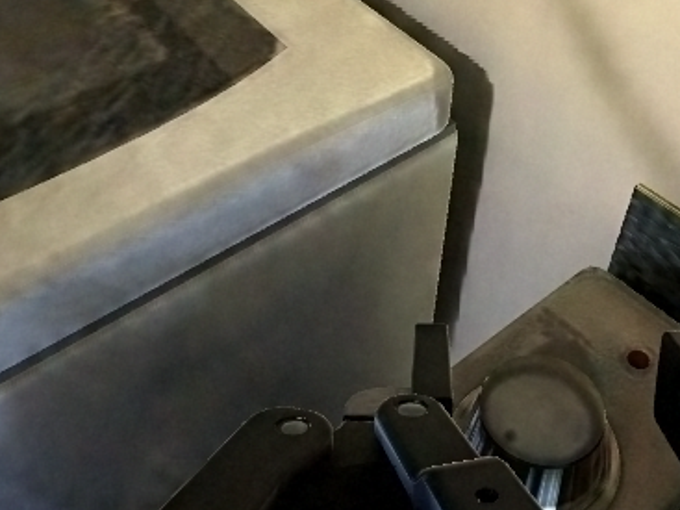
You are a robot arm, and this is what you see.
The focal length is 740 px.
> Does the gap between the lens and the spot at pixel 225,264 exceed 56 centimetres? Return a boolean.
false
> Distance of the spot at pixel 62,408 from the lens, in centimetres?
23.4
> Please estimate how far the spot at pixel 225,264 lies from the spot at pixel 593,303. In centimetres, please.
11.6
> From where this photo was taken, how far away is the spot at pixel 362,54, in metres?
0.257
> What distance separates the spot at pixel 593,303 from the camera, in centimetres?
22.8
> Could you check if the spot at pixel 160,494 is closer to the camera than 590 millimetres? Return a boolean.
true
